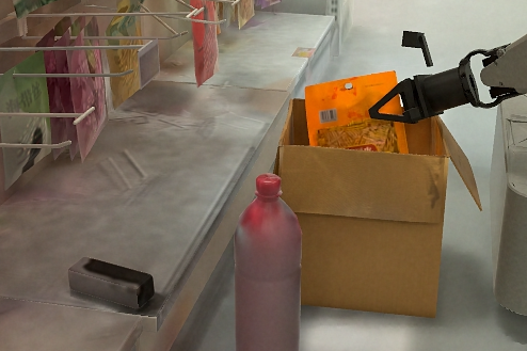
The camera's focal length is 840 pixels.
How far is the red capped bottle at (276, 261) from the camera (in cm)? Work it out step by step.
Real size ≈ 8.5 cm
Opposite edges: (234, 261), (300, 261)
Size in pixels = 300 - 234 = 66 px
Distance from the camera = focal length * real size / size in pixels = 840 * 8.5 / 66 = 108.2 cm
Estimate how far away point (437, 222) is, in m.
1.222
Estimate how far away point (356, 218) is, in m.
1.256
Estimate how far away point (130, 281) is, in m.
1.069
